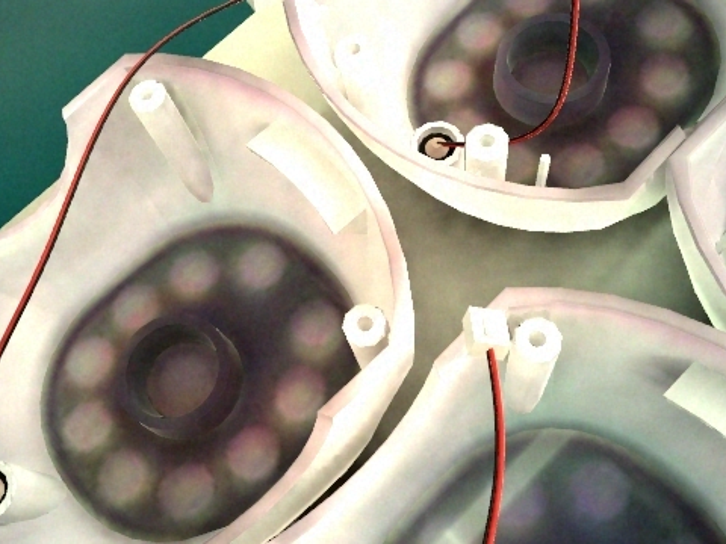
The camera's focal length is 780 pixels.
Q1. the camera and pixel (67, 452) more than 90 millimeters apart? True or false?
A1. true

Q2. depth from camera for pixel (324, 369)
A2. 128 millimeters

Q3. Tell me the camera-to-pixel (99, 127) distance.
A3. 95 millimeters

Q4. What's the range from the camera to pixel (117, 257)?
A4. 138 millimeters

